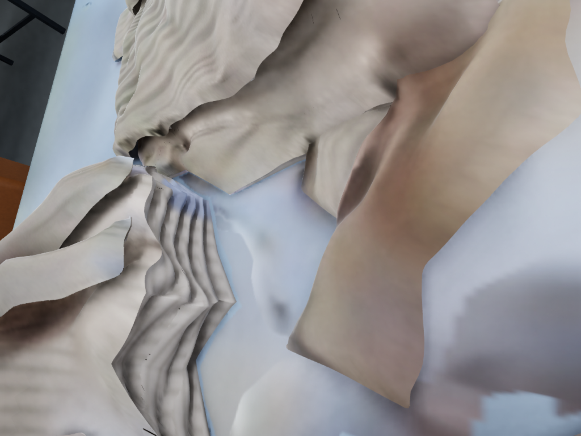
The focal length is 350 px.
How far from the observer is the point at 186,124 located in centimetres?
28.2

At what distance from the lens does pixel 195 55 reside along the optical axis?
22.2 cm

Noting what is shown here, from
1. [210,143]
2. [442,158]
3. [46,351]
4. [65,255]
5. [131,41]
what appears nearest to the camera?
[442,158]

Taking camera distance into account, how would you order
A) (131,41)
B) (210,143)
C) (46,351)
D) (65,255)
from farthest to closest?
1. (131,41)
2. (210,143)
3. (46,351)
4. (65,255)

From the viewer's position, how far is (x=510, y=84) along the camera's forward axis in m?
0.121

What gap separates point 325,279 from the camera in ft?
0.560

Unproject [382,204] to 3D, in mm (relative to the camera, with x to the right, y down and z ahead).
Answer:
(42, -6, 156)

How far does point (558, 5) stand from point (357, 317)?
13.6 centimetres

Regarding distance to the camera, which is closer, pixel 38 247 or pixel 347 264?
pixel 347 264

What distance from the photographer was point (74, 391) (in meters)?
0.211

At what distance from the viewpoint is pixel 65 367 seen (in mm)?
212

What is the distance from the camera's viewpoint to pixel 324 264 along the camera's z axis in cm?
17.3

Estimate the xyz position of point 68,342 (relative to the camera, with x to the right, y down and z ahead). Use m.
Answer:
(-0.137, 0.077, 0.213)

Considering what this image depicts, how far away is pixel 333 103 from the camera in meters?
0.203

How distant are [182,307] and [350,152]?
14.0 cm

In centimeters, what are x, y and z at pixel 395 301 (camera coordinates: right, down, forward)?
(4.5, 3.6, 14.9)

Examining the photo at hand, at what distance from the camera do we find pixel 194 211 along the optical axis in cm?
26.8

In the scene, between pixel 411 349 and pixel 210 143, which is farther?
pixel 210 143

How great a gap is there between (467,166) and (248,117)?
15.8 cm

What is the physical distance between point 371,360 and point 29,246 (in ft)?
0.730

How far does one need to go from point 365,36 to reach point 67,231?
20.7 cm

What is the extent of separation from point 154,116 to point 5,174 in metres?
0.610

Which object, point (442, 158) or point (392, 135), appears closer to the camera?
point (442, 158)
